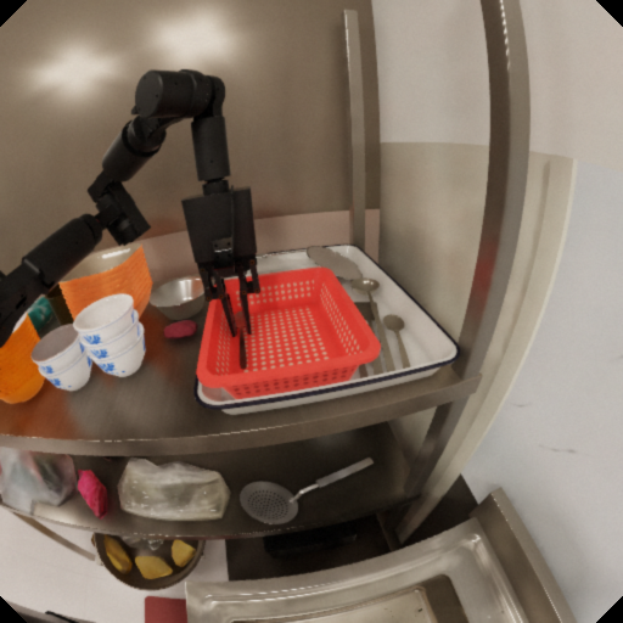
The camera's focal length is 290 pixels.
Q1. Give the depth of the steel bowl seen at <185, 297> relative to the camera. In centimetres, please. Answer in a sentence.
A1. Its depth is about 62.9 centimeters.

Q2. Range to the surface at <349, 307> in centimetres? Answer in a sentence.
A2. I'd estimate 43.3 centimeters.

Q3. Say the depth of the perforated skimmer seen at <265, 508>. In centimetres, please. Tell me briefly.
A3. Close to 59.3 centimeters.

Q4. Work out how far the rice bowls seen at <101, 335> is from the camera's viewpoint. In centimetres, please. Answer in a sentence.
A4. Its depth is about 35.0 centimeters.

Q5. If I'm looking through this camera, how far away is the soup ladle seen at <361, 285> in centimetres? Tell me briefly.
A5. Maybe 62.5 centimeters.

Q6. How much depth separates the surface at <387, 574> from the surface at <386, 285> in centimetres? Answer in a sentence.
A6. It's 23.5 centimeters deeper.

Q7. I want to know how far the translucent plastic bag seen at <153, 487> is from the camera. In centimetres, please. Tell me briefly.
A7. Estimated at 59.8 centimeters.

Q8. distance camera the enamel tray seen at <433, 347>
In centimetres, please. Answer in a sentence.
A8. The depth is 42.1 centimeters.

